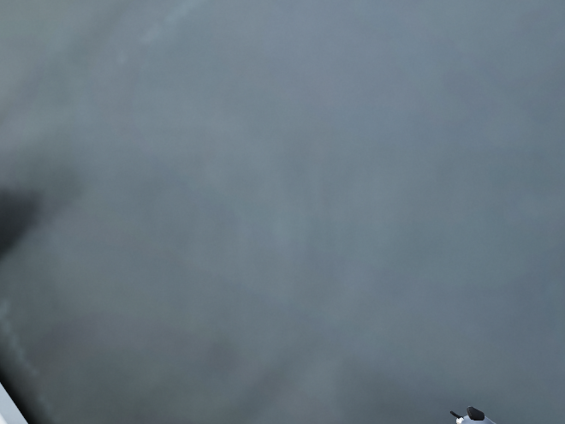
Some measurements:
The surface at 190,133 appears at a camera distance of 19.2 centimetres.
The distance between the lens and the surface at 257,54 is 19.1 centimetres.
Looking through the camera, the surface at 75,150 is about 19.8 centimetres away.
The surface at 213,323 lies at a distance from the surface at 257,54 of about 6.5 centimetres.
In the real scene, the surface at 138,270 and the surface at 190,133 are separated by 3.6 centimetres, point to point.
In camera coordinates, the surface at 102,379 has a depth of 18.5 centimetres.
